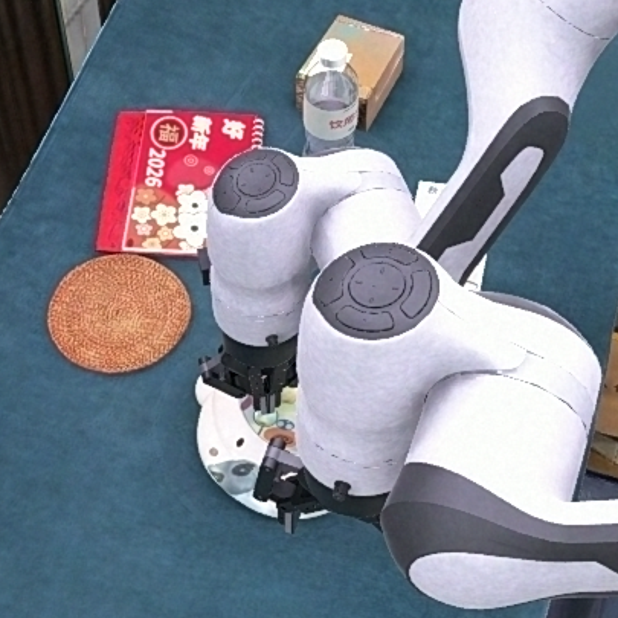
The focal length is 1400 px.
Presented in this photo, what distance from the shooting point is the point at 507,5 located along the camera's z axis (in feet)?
3.369

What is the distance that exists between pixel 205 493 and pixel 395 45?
619mm

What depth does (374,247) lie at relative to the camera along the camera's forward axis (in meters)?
0.801

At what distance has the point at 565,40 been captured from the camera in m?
1.026

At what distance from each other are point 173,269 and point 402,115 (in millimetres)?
357

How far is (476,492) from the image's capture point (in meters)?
0.744

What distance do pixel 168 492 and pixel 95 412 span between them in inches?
4.89

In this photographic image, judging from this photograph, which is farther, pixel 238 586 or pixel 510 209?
pixel 238 586

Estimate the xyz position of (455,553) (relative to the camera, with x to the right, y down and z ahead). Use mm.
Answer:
(78, 130, 744)

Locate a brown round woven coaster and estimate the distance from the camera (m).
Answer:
[118,305], 1.551 m

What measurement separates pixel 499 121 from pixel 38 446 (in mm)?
652

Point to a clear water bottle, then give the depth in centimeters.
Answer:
[322, 113], 152.2 centimeters

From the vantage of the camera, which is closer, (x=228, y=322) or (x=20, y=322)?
(x=228, y=322)

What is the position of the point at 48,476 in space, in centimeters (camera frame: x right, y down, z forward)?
(-26.8, 17.2, 143.4)

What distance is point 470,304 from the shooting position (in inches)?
31.23

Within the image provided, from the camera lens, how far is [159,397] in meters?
1.490

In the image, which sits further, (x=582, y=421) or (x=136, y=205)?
(x=136, y=205)

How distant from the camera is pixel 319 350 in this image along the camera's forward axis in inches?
31.19

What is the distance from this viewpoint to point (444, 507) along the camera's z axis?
2.435ft
